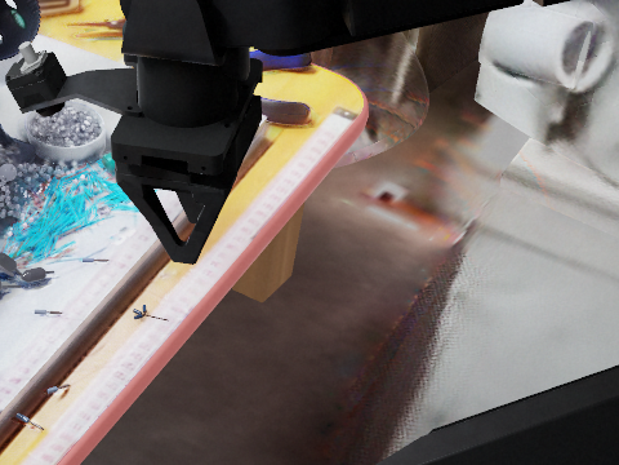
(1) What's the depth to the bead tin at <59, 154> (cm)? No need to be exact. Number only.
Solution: 155
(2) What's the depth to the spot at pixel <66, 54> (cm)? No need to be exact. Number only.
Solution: 165
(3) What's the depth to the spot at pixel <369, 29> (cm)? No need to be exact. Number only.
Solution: 133
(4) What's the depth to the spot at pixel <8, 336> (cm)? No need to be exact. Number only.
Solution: 142
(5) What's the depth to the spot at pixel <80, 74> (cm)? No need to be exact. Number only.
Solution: 141
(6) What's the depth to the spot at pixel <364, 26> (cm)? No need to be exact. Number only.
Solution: 132
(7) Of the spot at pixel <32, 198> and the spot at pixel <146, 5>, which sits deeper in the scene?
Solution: spot at pixel <32, 198>
